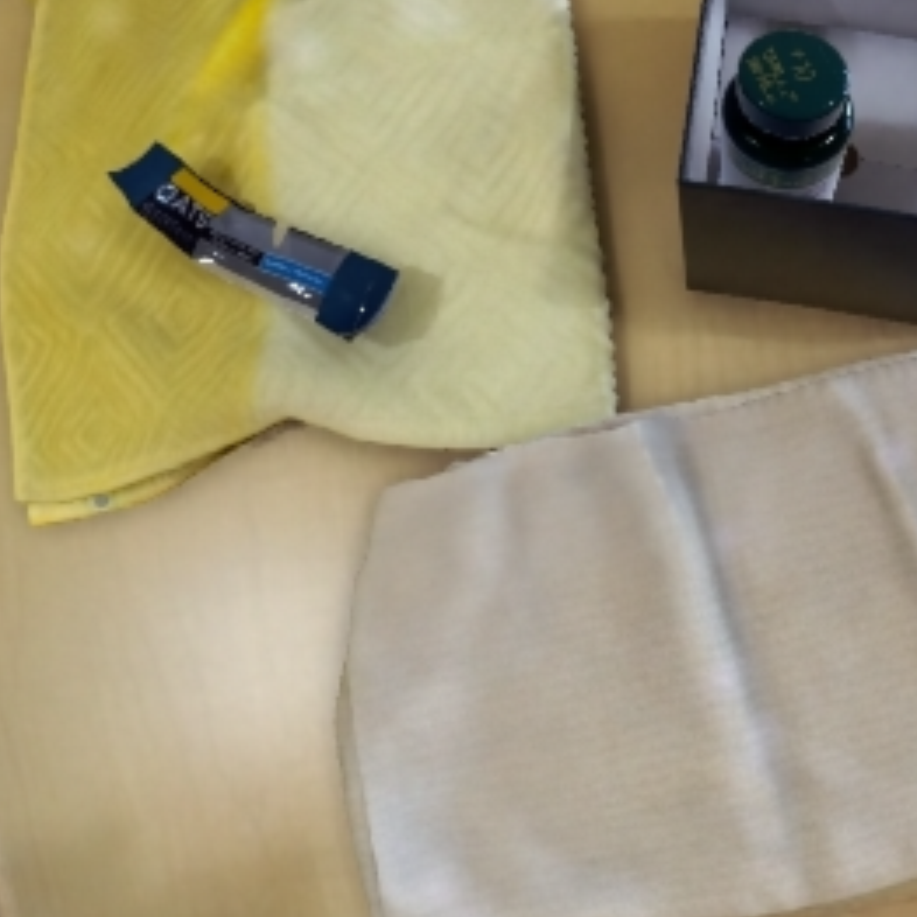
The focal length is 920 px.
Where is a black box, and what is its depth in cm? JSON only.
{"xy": [915, 166], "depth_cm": 38.6}
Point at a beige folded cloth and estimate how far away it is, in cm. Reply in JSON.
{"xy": [516, 771], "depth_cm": 37.7}
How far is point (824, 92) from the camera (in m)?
0.288
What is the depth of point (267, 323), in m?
0.409
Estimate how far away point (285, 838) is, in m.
0.398
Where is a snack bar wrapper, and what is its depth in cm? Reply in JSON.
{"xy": [159, 180], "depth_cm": 38.8}
